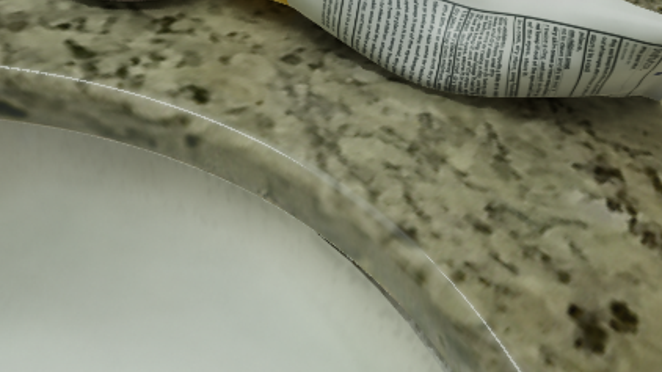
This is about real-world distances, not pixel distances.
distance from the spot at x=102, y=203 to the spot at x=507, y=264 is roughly 14 cm
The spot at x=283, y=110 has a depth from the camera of 22 cm.
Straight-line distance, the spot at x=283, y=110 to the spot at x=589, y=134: 10 cm.
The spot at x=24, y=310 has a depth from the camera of 27 cm.
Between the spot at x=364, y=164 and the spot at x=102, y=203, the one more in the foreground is the spot at x=364, y=164.
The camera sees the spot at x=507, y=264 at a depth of 19 cm.
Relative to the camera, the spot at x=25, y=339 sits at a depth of 27 cm.
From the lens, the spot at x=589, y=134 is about 23 cm away.
